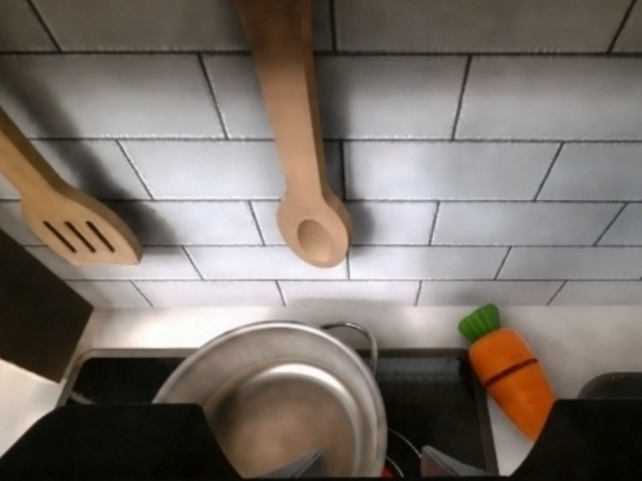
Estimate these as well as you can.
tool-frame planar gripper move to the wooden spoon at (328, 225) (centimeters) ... 2.1 left; 7.2 up
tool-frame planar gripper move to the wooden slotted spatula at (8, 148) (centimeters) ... 13.8 left; 10.8 up
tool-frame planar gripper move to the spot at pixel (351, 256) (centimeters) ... 1.2 left; 3.4 up
